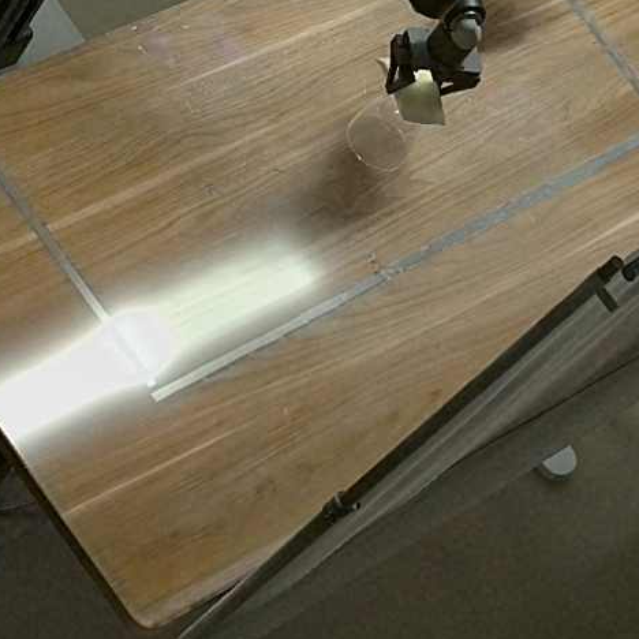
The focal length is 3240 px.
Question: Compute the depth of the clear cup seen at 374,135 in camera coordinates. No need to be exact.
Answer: Around 4.4 metres.

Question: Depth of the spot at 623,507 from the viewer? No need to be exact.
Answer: The depth is 5.5 metres.

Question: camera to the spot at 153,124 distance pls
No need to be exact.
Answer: Looks like 4.3 metres.

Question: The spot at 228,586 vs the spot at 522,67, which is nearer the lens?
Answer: Going with the spot at 228,586.

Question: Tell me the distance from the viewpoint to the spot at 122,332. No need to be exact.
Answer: 4.1 metres from the camera.

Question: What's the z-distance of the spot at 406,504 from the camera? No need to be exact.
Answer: It's 4.3 metres away.

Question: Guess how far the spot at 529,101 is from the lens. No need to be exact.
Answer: Depth: 4.6 metres.

